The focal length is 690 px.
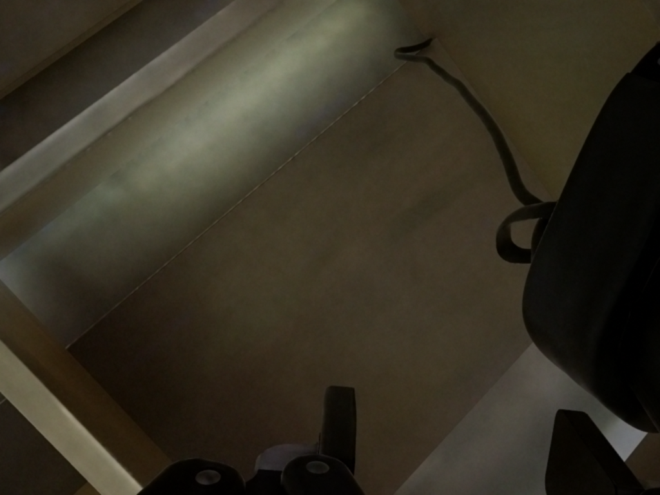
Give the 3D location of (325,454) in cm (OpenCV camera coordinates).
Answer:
(-0.1, 3.9, 12.9)

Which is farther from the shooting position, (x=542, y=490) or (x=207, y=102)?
(x=542, y=490)

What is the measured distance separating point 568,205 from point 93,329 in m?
0.437

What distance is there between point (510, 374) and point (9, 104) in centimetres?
56.7

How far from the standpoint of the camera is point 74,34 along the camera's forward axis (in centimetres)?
57.9

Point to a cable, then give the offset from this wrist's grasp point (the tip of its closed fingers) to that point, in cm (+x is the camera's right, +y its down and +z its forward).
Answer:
(519, 185), offset (5.8, -7.3, 15.0)

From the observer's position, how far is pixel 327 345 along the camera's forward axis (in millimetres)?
643

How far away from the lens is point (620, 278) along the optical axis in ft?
0.770

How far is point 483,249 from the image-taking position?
0.702 meters

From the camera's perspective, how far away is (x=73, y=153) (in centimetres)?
36.2

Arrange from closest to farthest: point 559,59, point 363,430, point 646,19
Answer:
point 646,19 → point 559,59 → point 363,430

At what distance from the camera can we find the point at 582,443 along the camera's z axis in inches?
5.69

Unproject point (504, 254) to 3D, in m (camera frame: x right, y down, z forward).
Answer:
(0.080, 0.003, 0.319)

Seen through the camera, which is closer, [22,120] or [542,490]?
[22,120]

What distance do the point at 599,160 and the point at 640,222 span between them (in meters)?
0.029

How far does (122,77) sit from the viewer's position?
0.638 meters

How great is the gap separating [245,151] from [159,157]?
0.269 feet

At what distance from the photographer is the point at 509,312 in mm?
709
